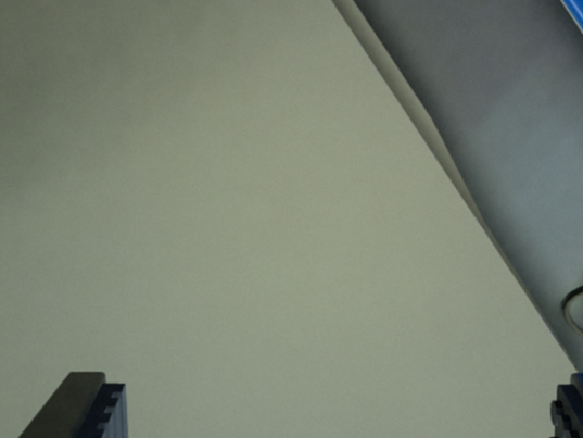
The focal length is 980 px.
Compared with the point at <339, 313>, is the point at <114, 425> farther from the camera? -> Nope
What distance separates the point at <267, 190> from the camera (millimetres)? Just the number. -> 227
Tell me the distance from the camera to the point at <141, 424>. Measure in millimetres. Just the number. -> 250
Tell me the distance from the viewpoint to the point at <477, 45>. Measure in millimetres. Just the number. -> 225
